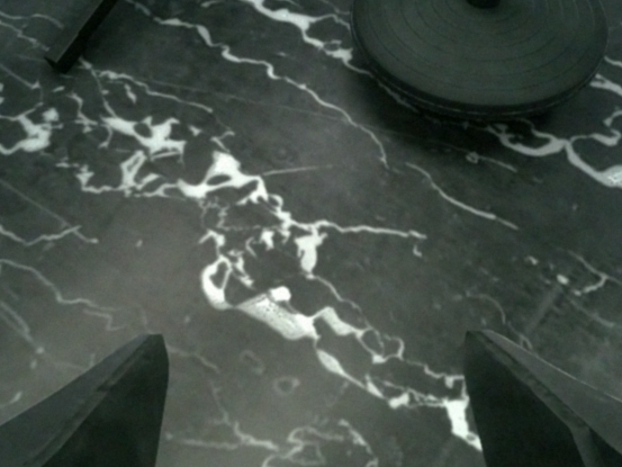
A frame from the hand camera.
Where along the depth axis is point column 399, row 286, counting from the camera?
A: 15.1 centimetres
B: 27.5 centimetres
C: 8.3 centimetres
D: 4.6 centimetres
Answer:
B
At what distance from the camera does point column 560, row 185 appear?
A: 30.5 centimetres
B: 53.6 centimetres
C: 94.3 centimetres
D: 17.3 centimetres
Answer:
A
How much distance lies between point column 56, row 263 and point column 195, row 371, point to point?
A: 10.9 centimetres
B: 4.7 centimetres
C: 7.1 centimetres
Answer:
C
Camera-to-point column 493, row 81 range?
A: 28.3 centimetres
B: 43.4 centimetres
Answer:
A
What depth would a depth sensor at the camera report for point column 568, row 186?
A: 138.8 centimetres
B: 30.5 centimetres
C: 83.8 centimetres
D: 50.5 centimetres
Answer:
B
